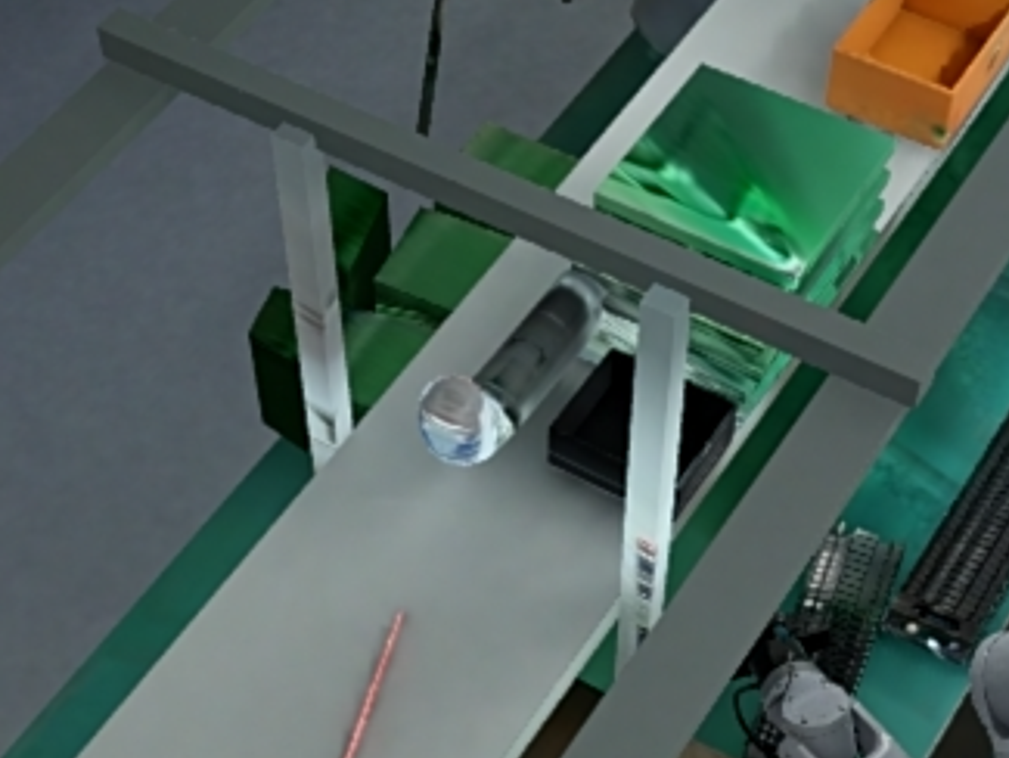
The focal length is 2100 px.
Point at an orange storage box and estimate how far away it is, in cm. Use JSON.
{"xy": [923, 97], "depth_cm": 282.2}
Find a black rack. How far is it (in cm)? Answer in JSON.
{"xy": [967, 591], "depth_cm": 298.5}
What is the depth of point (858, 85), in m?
2.868
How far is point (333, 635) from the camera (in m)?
2.454
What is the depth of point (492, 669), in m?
2.423
